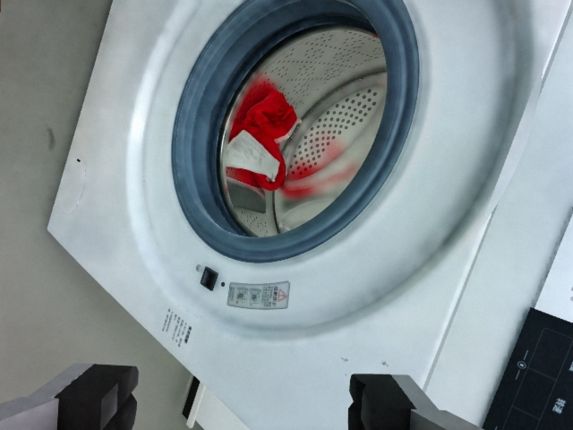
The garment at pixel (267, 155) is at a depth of 66.7 centimetres.
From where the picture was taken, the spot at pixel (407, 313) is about 22.8 centimetres away.
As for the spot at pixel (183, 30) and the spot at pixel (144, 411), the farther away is the spot at pixel (144, 411).
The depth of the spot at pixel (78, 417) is 6.2 centimetres.
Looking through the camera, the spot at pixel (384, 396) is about 6.9 centimetres away.
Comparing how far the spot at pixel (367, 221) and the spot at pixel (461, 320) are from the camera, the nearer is the spot at pixel (461, 320).
